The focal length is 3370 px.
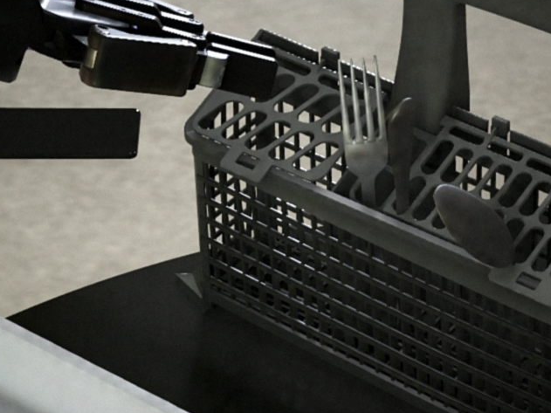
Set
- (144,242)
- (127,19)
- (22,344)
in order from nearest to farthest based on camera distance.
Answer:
(127,19) → (22,344) → (144,242)

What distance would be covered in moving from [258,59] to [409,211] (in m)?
0.12

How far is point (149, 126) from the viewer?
3.29 m

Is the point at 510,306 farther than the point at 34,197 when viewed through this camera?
No

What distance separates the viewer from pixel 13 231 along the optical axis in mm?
3157

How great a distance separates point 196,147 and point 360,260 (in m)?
0.11

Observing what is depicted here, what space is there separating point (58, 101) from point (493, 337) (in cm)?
162.7

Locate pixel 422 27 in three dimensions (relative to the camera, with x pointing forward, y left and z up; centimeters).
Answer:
(177.0, -7.7, 9.4)

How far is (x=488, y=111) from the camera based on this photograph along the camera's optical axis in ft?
10.83

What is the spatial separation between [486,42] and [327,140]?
1.62 m

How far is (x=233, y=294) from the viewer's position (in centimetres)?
187.3

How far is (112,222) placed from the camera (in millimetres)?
3167

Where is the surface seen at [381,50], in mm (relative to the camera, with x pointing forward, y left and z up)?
(3389, -106, 157)

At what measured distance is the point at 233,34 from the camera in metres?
3.42

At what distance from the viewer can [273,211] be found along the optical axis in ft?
5.93

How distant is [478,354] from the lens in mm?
1756

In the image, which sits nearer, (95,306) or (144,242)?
(95,306)

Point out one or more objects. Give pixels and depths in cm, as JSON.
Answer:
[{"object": "metal spoon", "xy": [478, 230], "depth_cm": 168.6}, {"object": "grey dishwasher cutlery basket", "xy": [489, 312], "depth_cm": 173.5}]
